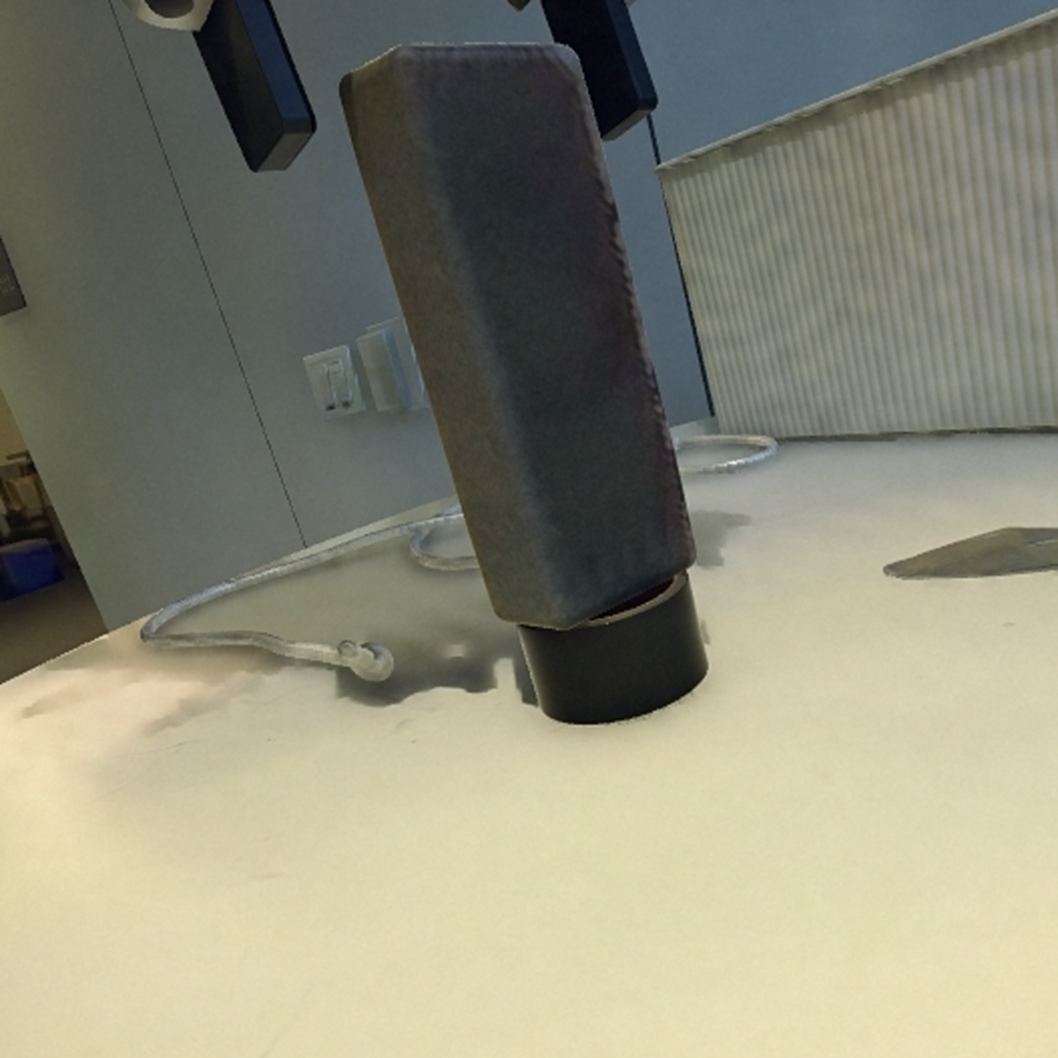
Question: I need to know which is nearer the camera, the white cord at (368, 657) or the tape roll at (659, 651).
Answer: The tape roll.

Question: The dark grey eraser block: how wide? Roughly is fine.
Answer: Approx. 2 in.

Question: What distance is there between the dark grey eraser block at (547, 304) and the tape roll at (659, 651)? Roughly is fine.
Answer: Approx. 3 in.

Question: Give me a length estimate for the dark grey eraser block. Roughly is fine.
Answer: Approx. 5 in.

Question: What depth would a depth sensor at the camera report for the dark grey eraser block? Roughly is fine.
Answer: Approx. 8 in.

